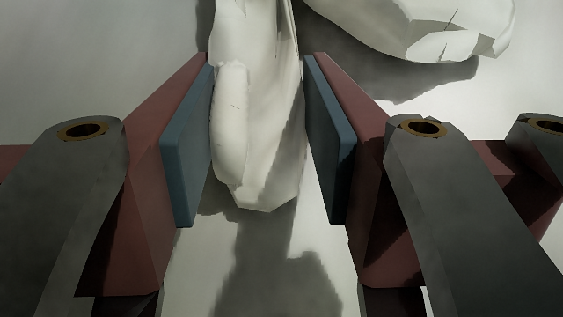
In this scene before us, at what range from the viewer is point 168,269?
110mm

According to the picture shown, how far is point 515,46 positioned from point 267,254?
126 mm

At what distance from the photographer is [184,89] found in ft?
0.235

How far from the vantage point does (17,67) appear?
0.401 ft

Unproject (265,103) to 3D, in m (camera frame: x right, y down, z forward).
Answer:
(-0.005, -0.016, 0.096)

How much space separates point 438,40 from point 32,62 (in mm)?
146

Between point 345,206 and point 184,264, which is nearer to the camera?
point 345,206

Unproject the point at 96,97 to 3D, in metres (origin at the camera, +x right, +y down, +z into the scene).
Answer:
(-0.069, -0.023, 0.121)

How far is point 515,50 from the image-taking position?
5.06 inches

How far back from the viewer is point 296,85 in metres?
0.096

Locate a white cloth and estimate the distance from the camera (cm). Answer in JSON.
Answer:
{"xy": [266, 161], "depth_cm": 9.7}

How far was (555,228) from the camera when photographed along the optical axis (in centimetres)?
11.6

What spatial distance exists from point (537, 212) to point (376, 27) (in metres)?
0.078

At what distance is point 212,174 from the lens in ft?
0.381

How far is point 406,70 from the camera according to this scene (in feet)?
0.413

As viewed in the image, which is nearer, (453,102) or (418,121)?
(418,121)

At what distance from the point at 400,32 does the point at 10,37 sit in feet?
0.473

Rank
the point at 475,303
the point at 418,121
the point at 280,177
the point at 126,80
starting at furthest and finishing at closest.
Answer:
the point at 126,80 → the point at 280,177 → the point at 418,121 → the point at 475,303
